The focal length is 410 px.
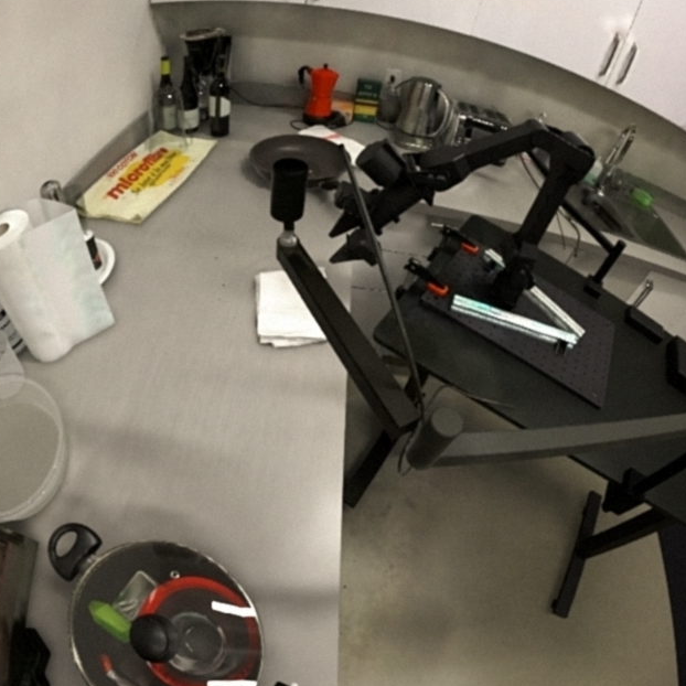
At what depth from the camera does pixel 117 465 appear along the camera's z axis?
58.1 cm

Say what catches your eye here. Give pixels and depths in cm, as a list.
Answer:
- clear plastic container (8,450): 52.8 cm
- paper towel roll (57,277): 58.5 cm
- printed cloth (157,178): 107.6 cm
- red moka pot (324,87): 130.5 cm

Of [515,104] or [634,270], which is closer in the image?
[634,270]

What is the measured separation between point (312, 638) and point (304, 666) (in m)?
0.046

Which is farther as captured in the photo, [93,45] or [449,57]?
[449,57]

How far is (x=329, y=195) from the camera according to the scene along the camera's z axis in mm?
1124

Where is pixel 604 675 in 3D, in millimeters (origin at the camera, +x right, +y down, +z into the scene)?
(1068, 1425, 1060)

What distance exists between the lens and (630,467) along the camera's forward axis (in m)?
0.655

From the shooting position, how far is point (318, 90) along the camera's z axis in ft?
4.322

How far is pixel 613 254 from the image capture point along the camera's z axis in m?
0.893

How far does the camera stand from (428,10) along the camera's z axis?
956 mm

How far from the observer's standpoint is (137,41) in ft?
3.173

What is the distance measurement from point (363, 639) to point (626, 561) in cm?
127.6

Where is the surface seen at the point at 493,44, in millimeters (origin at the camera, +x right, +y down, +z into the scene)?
(578, -1191, 1244)

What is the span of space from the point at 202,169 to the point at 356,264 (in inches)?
24.53

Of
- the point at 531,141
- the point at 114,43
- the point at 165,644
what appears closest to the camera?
the point at 165,644

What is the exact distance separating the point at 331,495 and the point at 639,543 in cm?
183.6

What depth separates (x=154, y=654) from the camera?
1.021 ft
